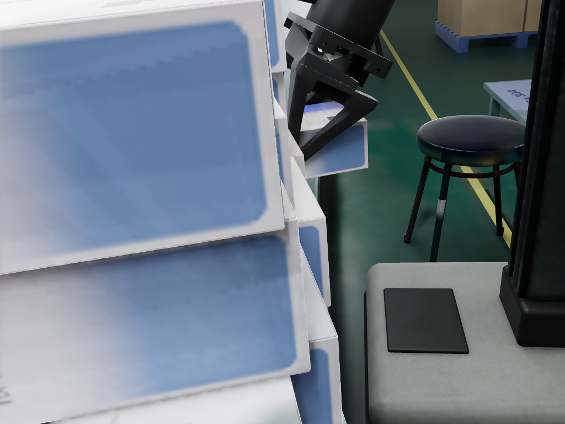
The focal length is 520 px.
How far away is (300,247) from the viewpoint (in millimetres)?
171

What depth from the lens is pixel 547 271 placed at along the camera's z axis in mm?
916

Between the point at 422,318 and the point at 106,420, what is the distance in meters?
1.010

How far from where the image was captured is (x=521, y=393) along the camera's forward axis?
2.860 feet

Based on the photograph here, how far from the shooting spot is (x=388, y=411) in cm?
88.3

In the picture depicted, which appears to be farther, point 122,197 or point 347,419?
point 347,419

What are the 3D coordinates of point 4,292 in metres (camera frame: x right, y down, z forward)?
(-0.053, 0.015, 0.098)

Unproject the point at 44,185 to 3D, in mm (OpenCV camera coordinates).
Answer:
(-40, -4, 86)

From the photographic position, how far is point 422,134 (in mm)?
1381

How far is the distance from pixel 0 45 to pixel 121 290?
0.049 meters

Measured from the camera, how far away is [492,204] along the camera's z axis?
1892 mm

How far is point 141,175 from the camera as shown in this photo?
8.8 centimetres

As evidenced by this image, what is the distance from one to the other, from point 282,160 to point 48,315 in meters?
0.089

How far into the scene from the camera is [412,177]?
2.164 metres

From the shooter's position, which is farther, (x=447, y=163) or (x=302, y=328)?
(x=447, y=163)

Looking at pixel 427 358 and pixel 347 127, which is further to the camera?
pixel 427 358

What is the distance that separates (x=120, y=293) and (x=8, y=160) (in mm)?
33

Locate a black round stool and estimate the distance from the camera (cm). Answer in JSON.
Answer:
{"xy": [504, 136], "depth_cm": 130.4}
